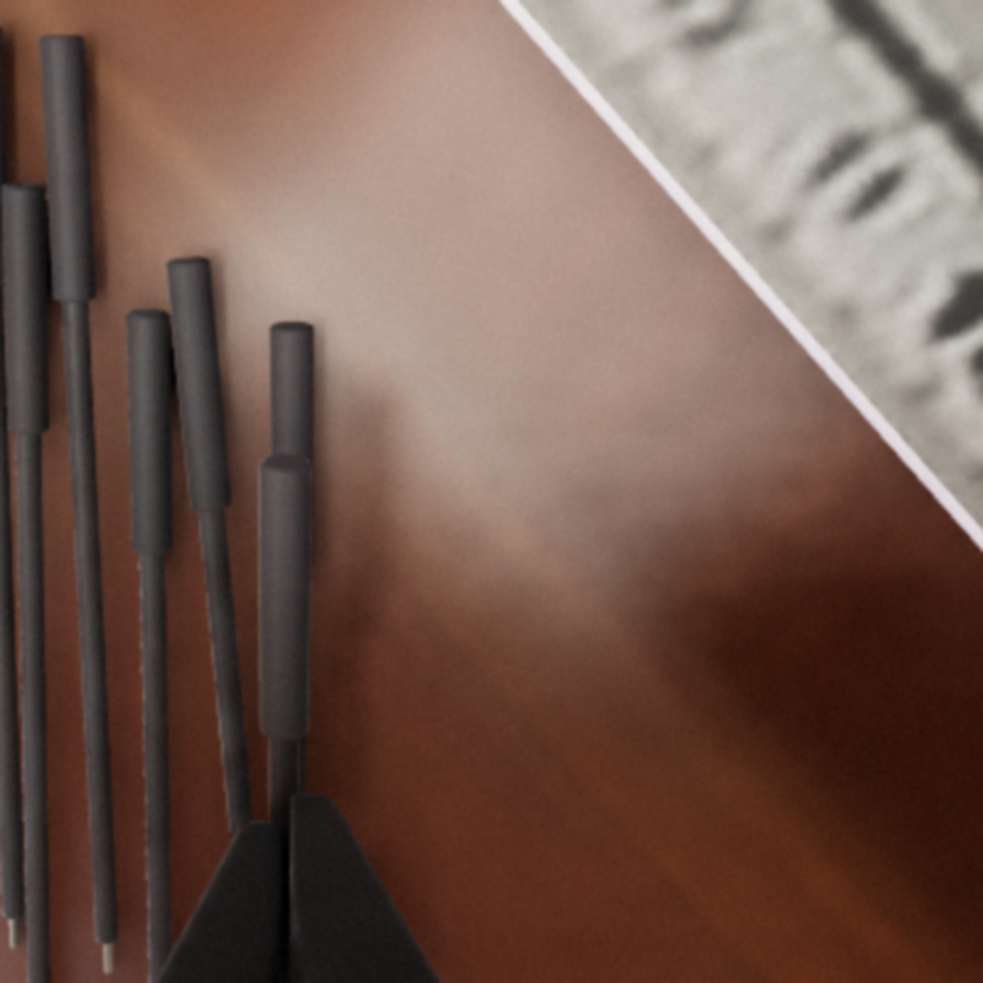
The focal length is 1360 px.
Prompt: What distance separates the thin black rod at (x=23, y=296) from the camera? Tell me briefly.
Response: It's roughly 119 mm from the lens.

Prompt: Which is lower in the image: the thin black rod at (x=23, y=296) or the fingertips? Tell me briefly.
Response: The fingertips are lower in the image.

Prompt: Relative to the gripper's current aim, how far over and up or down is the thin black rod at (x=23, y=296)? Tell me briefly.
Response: Shift 23 mm left and 38 mm up.

